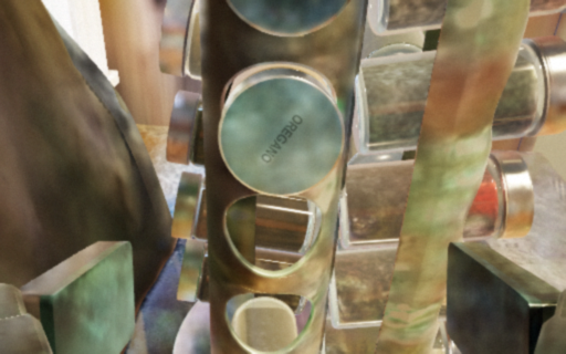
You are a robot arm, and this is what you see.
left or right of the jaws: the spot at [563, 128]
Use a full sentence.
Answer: In the photo, the spot at [563, 128] is found to the right of the gripper.
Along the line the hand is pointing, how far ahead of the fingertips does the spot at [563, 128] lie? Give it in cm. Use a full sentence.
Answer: Measured along the approach axis, the fingertips are short of the spot at [563, 128] by 10.3 centimetres.
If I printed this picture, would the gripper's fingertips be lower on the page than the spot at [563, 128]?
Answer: Yes.
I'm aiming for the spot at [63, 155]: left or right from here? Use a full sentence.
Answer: Compared with the jaws, the spot at [63, 155] is off to the left.
